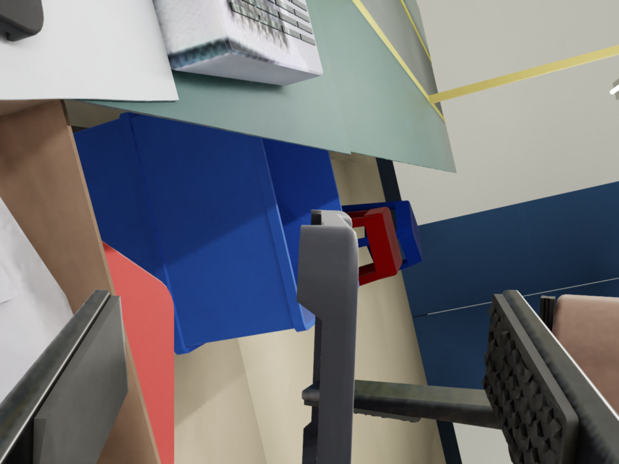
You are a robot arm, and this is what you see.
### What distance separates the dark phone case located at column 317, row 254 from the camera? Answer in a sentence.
The distance between the lens and the dark phone case located at column 317, row 254 is 147mm.

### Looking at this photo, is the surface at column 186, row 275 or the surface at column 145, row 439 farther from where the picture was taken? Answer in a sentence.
Of the pair the surface at column 186, row 275 and the surface at column 145, row 439, the one farther out is the surface at column 186, row 275.

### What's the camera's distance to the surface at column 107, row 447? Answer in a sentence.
Relative to the camera, the surface at column 107, row 447 sits at a depth of 429mm.

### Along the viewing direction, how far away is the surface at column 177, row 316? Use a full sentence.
The distance between the camera and the surface at column 177, row 316 comes out to 1439mm.

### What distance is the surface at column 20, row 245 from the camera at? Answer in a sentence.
In camera coordinates, the surface at column 20, row 245 has a depth of 370mm.

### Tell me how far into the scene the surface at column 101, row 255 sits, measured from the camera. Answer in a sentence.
As far as I can tell, the surface at column 101, row 255 is 414mm from the camera.

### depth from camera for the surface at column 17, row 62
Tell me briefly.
The surface at column 17, row 62 sits 331mm from the camera.

